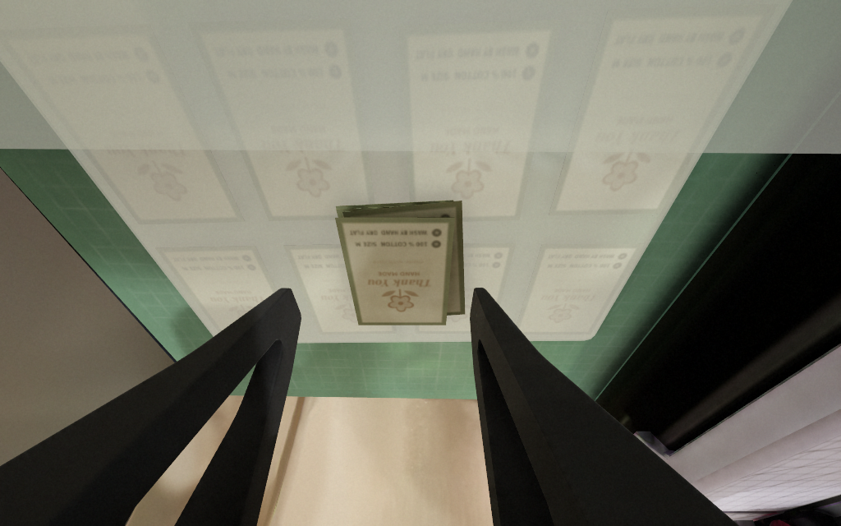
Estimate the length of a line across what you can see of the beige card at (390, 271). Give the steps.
True span ≈ 4.4 cm
Endpoints: (346, 271), (450, 271)
Span in pixels = 450 − 346 = 104 px
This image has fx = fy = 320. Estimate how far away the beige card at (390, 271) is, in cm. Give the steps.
Distance from the camera = focal length × true span ÷ span in pixels = 320 × 4.4 ÷ 104 = 13.5 cm
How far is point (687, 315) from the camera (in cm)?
14.7
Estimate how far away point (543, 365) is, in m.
0.060
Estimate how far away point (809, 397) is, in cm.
11.0
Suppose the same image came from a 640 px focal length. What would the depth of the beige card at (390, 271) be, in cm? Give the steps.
Distance from the camera = focal length × true span ÷ span in pixels = 640 × 4.4 ÷ 104 = 27.1 cm
